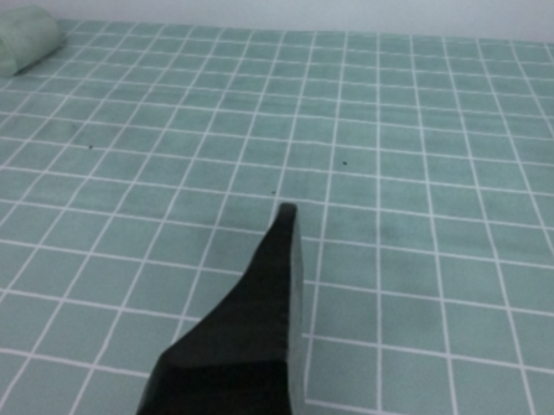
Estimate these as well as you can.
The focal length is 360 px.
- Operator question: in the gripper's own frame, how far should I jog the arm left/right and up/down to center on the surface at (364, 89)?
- 1.4 centimetres to the right, 6.8 centimetres down.
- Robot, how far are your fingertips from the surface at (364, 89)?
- 35.5 centimetres.
